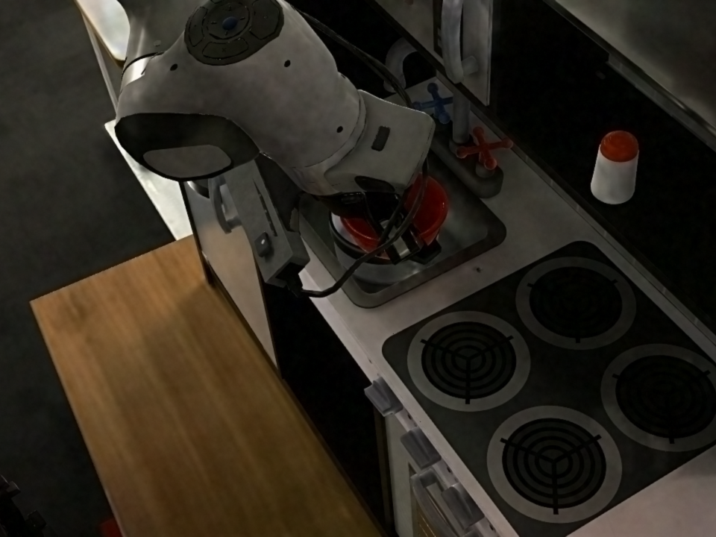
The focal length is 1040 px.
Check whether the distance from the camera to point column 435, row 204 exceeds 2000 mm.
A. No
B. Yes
A
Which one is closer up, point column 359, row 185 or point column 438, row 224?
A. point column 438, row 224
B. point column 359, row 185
B
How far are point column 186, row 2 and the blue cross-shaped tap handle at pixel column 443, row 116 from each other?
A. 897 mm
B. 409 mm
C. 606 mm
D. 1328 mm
B
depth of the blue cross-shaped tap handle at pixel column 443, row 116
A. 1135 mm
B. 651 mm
A
